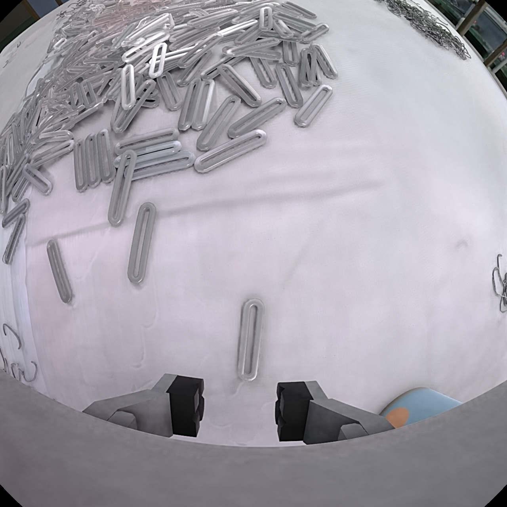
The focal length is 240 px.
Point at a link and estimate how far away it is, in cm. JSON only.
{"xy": [47, 182], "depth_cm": 15.9}
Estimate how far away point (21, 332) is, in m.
0.15
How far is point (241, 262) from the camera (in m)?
0.16
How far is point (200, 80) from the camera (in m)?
0.16
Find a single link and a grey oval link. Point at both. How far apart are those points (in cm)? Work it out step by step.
Single link: at (207, 128), depth ≈ 16.3 cm
Grey oval link: at (255, 366), depth ≈ 14.7 cm
Difference in the image plane ≈ 17.7 cm
Depth difference = 16.3 − 14.7 = 1.6 cm
Distance = √(difference in the image plane² + depth difference²) = √(17.7² + 1.6²) = 17.8 cm
